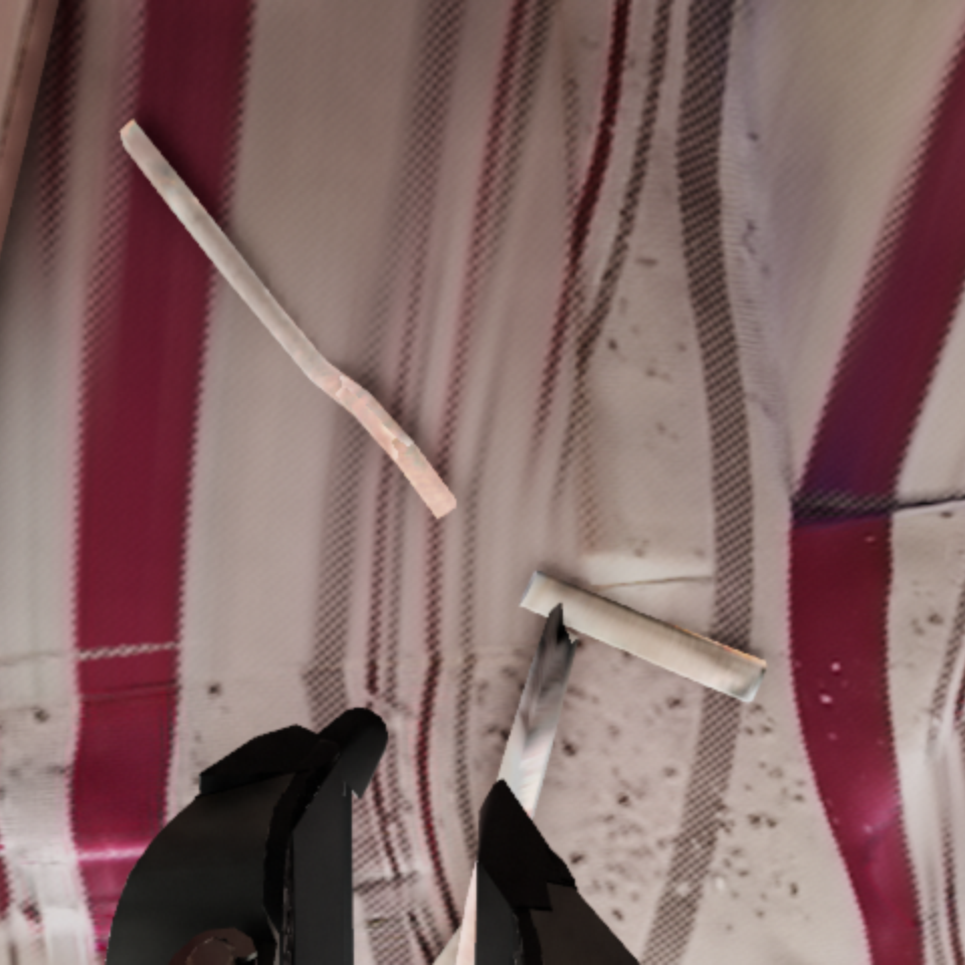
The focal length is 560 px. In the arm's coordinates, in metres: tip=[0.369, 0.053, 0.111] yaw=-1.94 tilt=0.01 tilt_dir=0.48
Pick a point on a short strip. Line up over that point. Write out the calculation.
Short strip: pixel (545, 712)
Where the gripper would land: (426, 720)
Offset right in the picture ≈ 0.031 m
Offset up in the picture ≈ 0.006 m
Picture right, in the arm's axes = (cos(yaw), sin(yaw)) = (cos(-1.94), sin(-1.94)) = (-0.361, -0.933)
Picture up, in the arm's axes = (-sin(yaw), cos(yaw)) = (0.933, -0.361)
Move = offset right * picture right + offset up * picture up = 0.031 * (-0.361, -0.933) + 0.006 * (0.933, -0.361) = (-0.006, -0.031) m
Goal = tip + move = (0.369, 0.053) + (-0.006, -0.031) = (0.363, 0.022) m
Distance to move = sqrt((-0.006)^2 + (-0.031)^2) = 0.032 m
Already lined up (within 0.02 m)? 0.032 >= 0.02, so no
